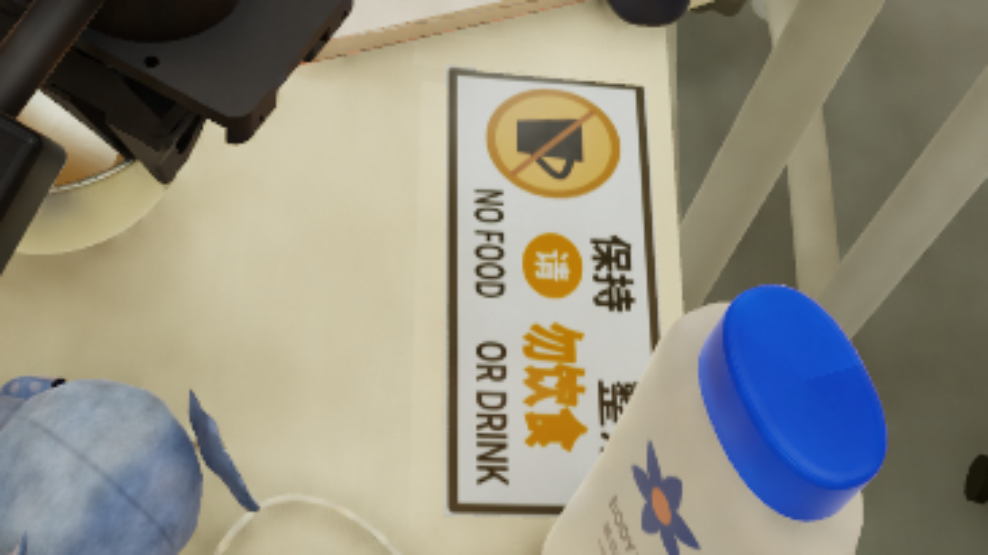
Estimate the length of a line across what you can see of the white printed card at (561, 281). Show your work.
Real size ~ 9.9 cm
Edge pixels: (414, 280), (657, 283)
Apparent size = sqrt((657 - 414)**2 + (283 - 280)**2) = 243 px
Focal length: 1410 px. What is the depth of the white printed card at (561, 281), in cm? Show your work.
Depth = focal length * real size / apparent size = 1410 * 9.9 / 243 = 57.4 cm
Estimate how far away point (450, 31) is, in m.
0.620
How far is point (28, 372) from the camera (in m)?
0.517
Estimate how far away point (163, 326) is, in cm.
53.3
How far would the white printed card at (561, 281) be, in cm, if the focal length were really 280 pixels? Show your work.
Depth = focal length * real size / apparent size = 280 * 9.9 / 243 = 11.4 cm
